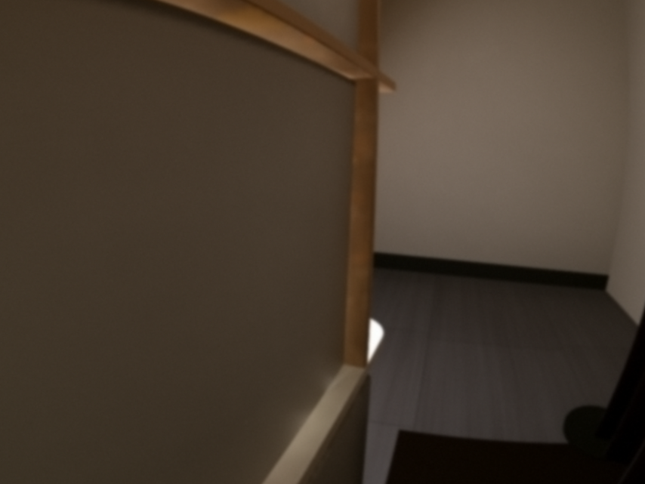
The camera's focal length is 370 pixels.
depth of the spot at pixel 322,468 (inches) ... 9
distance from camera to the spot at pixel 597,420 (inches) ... 33
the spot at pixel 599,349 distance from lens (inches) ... 48
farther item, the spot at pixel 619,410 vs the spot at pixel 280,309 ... spot at pixel 619,410
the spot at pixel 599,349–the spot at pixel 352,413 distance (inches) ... 60
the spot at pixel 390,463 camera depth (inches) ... 32
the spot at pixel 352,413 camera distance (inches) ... 12
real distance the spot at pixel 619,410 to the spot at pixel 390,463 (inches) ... 26
